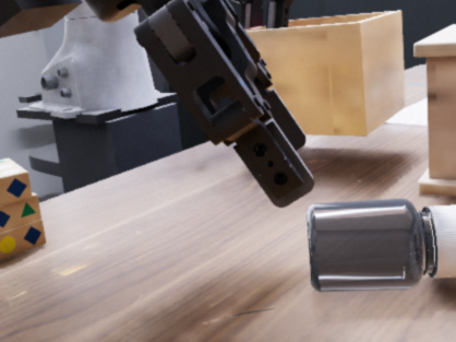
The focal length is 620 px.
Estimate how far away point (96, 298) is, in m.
0.35
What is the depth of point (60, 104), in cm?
97.3
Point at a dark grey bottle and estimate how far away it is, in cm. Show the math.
Pixel: (359, 259)
Edges: (308, 248), (437, 242)
Apparent size = sqrt((437 - 308)^2 + (248 - 242)^2) = 129 px
True size ≈ 6.3 cm
Depth = focal length * true size / apparent size = 620 * 6.3 / 129 = 30.3 cm
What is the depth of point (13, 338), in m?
0.32
